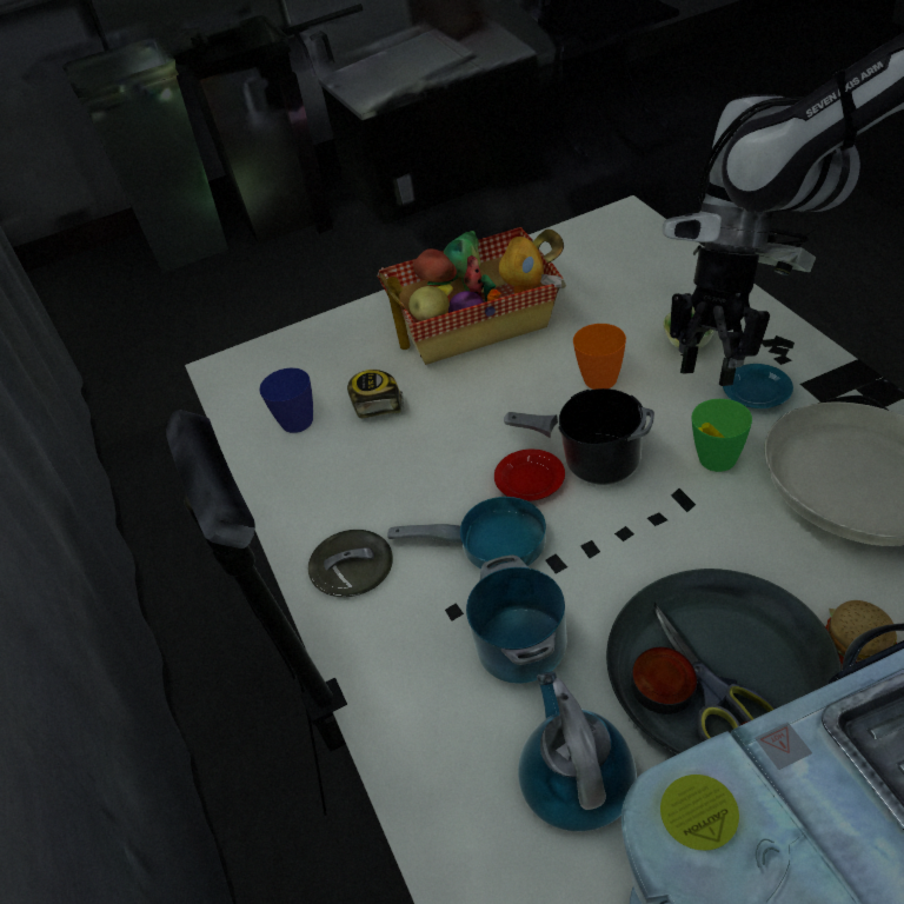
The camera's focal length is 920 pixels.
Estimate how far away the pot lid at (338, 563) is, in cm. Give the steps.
Physical size ≈ 11.5 cm
Edges: (308, 563), (392, 563)
Apparent size = 392 - 308 = 84 px
Depth = focal length · physical size / apparent size = 920 · 11.5 / 84 = 126.0 cm
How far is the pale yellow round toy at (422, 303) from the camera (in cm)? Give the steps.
Physical size ≈ 6.1 cm
Edges: (409, 308), (447, 296)
Apparent size = √((447 - 409)² + (308 - 296)²) = 40 px
Depth = focal length · physical size / apparent size = 920 · 6.1 / 40 = 140.3 cm
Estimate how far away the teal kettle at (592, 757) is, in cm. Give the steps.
Physical size ≈ 11.6 cm
Edges: (525, 743), (635, 767)
Apparent size = √((635 - 525)² + (767 - 743)²) = 113 px
Depth = focal length · physical size / apparent size = 920 · 11.6 / 113 = 94.4 cm
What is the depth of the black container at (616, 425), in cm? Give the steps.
Physical size ≈ 13.5 cm
Edges: (585, 481), (615, 389)
Apparent size = √((615 - 585)² + (481 - 389)²) = 97 px
Depth = focal length · physical size / apparent size = 920 · 13.5 / 97 = 128.0 cm
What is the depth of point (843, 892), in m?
0.679
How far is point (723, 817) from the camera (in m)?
0.730
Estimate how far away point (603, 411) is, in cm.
131.6
